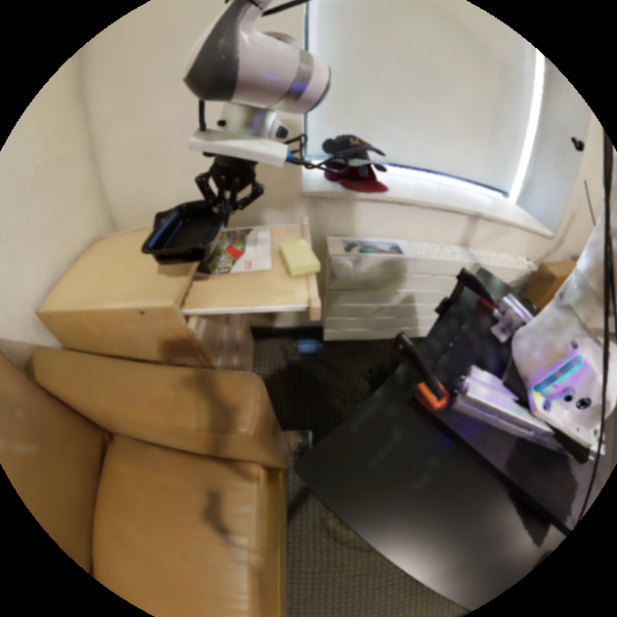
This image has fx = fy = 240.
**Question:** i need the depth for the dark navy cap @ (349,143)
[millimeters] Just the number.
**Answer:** 656

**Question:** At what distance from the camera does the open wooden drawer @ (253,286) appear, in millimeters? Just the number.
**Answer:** 482

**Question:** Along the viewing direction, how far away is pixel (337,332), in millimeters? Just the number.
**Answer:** 1006

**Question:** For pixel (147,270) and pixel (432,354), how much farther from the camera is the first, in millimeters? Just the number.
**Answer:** 155

